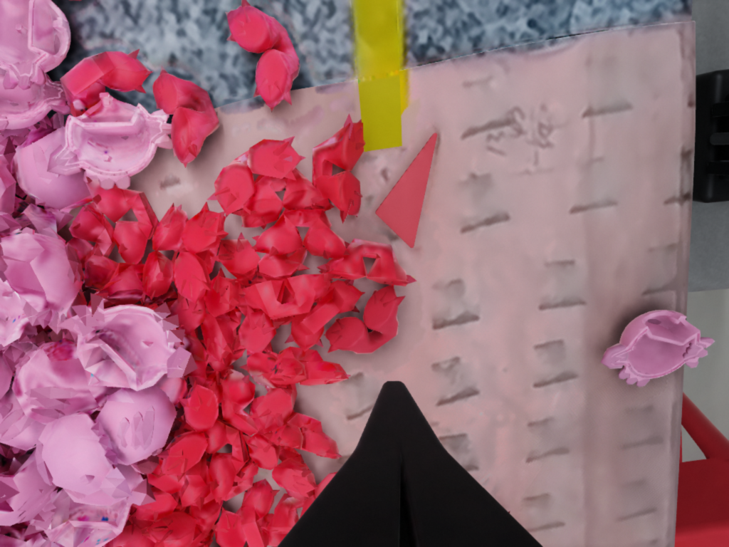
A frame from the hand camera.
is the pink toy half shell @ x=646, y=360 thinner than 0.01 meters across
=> No
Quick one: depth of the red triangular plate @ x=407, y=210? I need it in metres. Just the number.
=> 0.176
